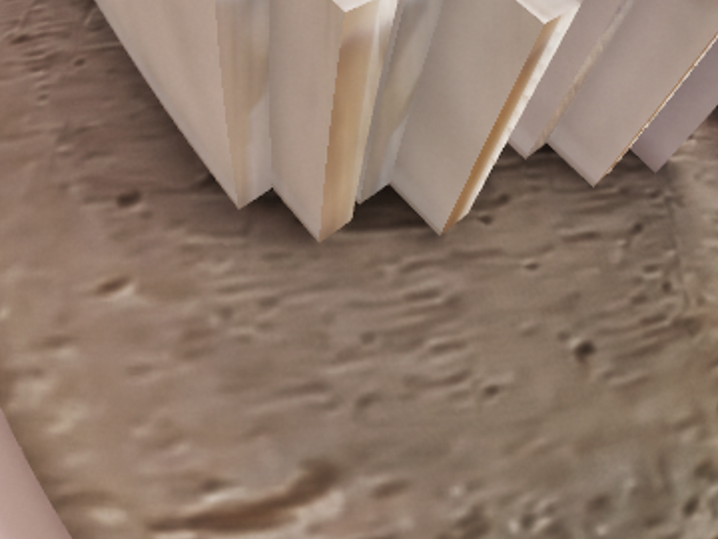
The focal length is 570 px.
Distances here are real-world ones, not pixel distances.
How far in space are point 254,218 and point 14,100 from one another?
9.5 centimetres

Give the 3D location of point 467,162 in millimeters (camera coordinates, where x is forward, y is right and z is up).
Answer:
(126, 25, 24)

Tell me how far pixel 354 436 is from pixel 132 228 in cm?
7.9

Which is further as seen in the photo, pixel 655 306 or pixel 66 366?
pixel 655 306

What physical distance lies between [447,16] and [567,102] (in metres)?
0.07

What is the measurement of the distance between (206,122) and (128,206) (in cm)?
3.8

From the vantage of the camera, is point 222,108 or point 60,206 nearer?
point 222,108

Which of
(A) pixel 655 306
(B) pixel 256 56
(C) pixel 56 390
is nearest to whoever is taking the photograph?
(B) pixel 256 56

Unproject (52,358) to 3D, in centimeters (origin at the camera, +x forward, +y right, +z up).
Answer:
(13.3, -7.9, -2.5)

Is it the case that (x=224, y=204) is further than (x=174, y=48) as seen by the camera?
Yes

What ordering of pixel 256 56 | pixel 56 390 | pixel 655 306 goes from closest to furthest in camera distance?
pixel 256 56 → pixel 56 390 → pixel 655 306

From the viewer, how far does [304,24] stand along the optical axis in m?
0.09

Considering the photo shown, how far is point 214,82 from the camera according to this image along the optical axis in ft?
0.37

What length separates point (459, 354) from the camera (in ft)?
0.47

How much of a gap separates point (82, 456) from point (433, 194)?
11.2 centimetres

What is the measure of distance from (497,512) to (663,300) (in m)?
0.08

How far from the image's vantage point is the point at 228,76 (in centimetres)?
10.8

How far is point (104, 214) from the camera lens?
0.15 metres

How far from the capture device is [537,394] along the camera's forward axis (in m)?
0.14

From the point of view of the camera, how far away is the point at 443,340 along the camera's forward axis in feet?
0.48

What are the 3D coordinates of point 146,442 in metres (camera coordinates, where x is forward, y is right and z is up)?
(0.128, -0.052, -0.042)

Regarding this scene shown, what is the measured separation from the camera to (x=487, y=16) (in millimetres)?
94

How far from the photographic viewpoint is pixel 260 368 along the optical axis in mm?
139
